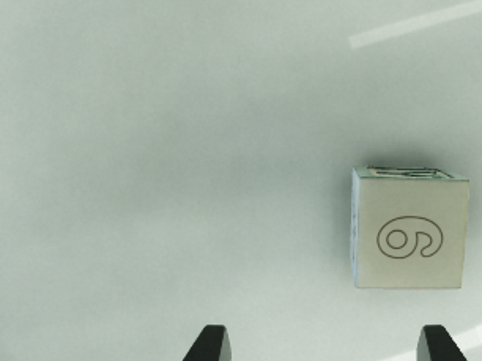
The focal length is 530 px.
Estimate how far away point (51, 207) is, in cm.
16.9
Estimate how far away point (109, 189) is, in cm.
16.7
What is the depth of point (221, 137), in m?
0.164
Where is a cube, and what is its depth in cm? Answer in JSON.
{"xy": [416, 223], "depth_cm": 13.7}
